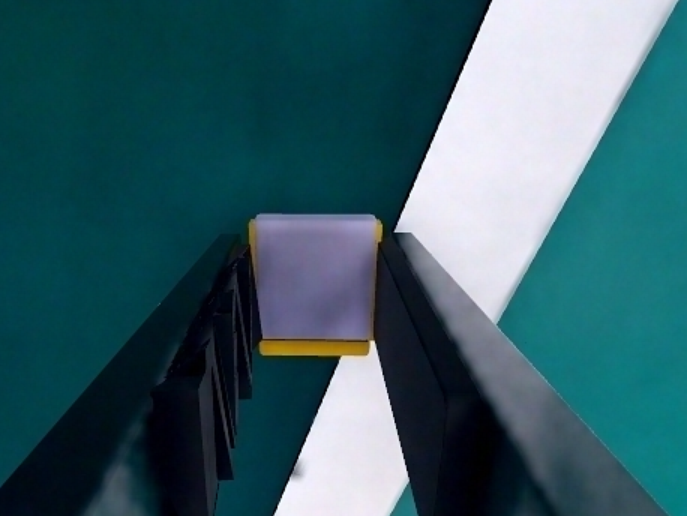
Input: If I drew a straight line from the small square block at (305, 278) to the point at (356, 32), how long would it be?
Output: about 5.9 centimetres
Input: Report the point-to-point distance between the point at (252, 453) and the point at (525, 213).
Output: about 10.9 centimetres
Input: Please give distance of the point at (464, 278) from the point at (639, 414).
Output: about 7.4 centimetres
Input: Quick one: the small square block at (305, 278) nearer the lens than the point at (639, 414)?
Output: yes
Input: The point at (458, 255) or the point at (252, 453), which one's closer?
Output: the point at (458, 255)
Input: Could you estimate how far the point at (356, 32) is from the camera?
Output: about 10.2 centimetres
Input: Compute the norm of the vector from the point at (348, 270) to the point at (458, 255).
Output: about 4.8 centimetres
Input: Pick the farther one: the point at (525, 213) or the point at (348, 270).
Output: the point at (525, 213)
